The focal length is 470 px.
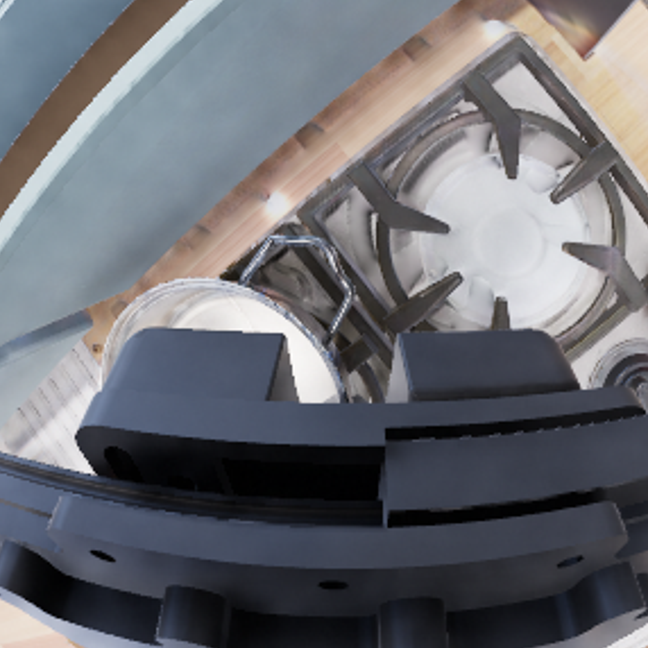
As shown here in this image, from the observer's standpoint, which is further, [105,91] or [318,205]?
[318,205]

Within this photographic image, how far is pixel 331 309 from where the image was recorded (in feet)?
0.748

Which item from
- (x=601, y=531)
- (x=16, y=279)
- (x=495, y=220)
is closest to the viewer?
(x=601, y=531)

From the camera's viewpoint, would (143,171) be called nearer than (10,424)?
Yes

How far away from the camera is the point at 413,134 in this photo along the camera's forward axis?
195 millimetres

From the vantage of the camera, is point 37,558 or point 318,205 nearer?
point 37,558

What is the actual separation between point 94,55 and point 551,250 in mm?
192

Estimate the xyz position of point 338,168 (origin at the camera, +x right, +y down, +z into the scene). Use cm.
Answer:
(0.7, -7.4, 21.8)

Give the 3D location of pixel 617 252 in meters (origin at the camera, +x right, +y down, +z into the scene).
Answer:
(0.126, -0.026, 0.175)

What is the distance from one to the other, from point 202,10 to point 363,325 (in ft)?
0.543

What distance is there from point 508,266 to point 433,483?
0.179 m

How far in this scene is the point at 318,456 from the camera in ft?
0.138

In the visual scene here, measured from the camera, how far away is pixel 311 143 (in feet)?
0.735

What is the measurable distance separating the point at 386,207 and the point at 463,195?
1.43 inches

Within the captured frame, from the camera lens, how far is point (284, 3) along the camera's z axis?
3.17 inches

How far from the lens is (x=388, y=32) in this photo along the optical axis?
0.453 feet

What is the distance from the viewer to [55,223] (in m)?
0.098

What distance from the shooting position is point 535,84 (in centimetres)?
18.3

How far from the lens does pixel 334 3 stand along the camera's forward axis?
0.308 feet

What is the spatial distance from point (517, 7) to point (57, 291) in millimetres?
242

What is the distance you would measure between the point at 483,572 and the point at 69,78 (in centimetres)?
13.1

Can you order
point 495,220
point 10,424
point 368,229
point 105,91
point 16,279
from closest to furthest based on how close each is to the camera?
point 105,91 < point 16,279 < point 495,220 < point 368,229 < point 10,424

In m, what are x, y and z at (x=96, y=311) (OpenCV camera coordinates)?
(-0.143, -0.003, 0.275)
